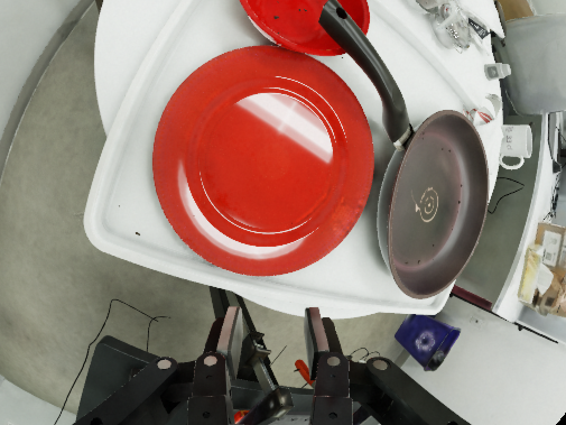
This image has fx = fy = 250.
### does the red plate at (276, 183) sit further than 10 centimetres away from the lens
yep

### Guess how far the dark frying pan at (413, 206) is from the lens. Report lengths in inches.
14.7 inches or so.

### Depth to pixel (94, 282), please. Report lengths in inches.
Looks like 33.3 inches.

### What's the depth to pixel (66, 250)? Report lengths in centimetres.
77.6 centimetres, roughly.

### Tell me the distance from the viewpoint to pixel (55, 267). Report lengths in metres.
Depth: 0.764 metres.

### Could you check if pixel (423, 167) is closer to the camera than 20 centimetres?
nope

